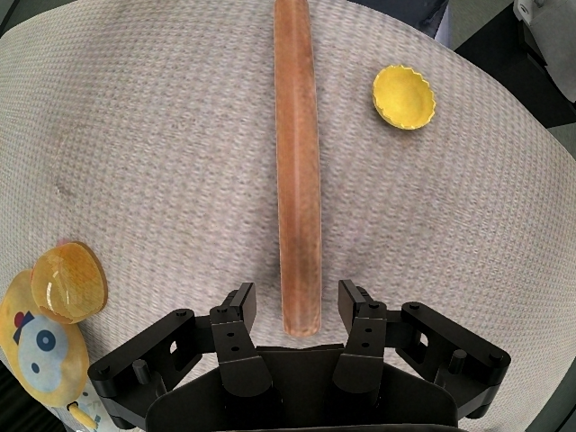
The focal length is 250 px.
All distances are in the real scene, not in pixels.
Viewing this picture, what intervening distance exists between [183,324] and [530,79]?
0.42 meters

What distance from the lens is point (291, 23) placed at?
0.13 metres

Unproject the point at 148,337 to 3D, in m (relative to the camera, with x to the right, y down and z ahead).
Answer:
(-0.053, 0.046, 0.076)

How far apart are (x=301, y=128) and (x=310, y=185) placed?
3.4cm

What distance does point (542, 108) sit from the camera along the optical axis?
0.19m

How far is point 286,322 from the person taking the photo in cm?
15.1

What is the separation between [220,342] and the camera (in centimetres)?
7.0

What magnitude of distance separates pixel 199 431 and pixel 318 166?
5.36 inches

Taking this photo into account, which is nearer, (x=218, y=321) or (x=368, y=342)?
(x=368, y=342)

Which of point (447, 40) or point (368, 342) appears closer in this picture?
point (368, 342)

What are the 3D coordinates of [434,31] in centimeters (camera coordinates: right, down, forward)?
(23.6, -29.8, 27.1)

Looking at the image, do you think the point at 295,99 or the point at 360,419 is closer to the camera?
the point at 360,419

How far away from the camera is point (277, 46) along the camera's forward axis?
0.14 meters

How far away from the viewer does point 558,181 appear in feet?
0.52

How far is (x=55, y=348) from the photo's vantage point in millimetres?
125

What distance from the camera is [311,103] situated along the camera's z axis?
0.449 feet

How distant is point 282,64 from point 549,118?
1.311 ft
